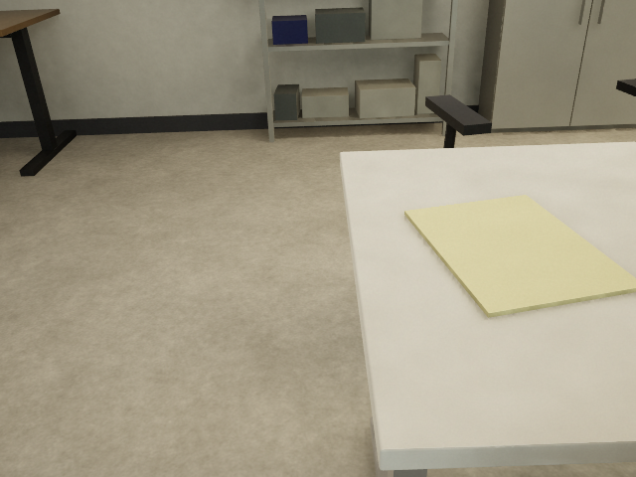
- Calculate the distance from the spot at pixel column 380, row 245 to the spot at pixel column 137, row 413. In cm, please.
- About 101cm.
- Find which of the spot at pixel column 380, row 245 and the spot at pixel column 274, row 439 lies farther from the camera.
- The spot at pixel column 274, row 439.
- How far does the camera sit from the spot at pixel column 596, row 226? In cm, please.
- About 87cm.
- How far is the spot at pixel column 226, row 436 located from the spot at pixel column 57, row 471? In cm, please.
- About 40cm.
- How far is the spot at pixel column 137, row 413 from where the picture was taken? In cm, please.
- About 154cm.
